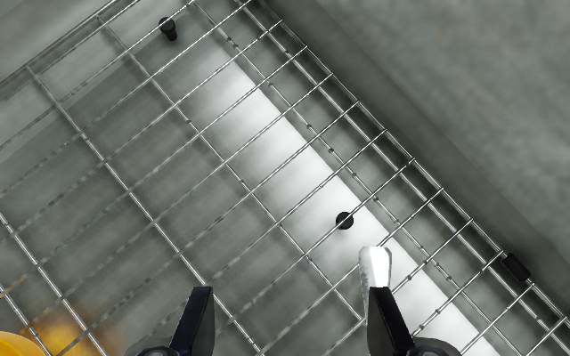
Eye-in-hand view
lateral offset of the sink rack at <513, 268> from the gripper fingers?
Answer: From here, 14.3 centimeters right.
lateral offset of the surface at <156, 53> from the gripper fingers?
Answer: From here, 9.8 centimeters left.
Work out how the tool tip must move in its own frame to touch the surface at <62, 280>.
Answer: It's 15.6 centimeters left, 6.7 centimeters down and 15.2 centimeters forward.
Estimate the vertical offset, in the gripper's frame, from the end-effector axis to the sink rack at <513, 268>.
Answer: Shift 4.7 centimeters down.
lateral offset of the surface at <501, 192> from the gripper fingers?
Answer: From here, 13.2 centimeters right.
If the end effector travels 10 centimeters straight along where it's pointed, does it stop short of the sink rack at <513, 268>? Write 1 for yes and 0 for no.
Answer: 1
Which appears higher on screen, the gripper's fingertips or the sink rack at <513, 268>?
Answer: The sink rack at <513, 268> is higher in the picture.
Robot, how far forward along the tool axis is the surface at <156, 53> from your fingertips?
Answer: 21.9 centimeters forward.
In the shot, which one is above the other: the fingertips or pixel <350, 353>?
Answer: In the shot, the fingertips are above pixel <350, 353>.
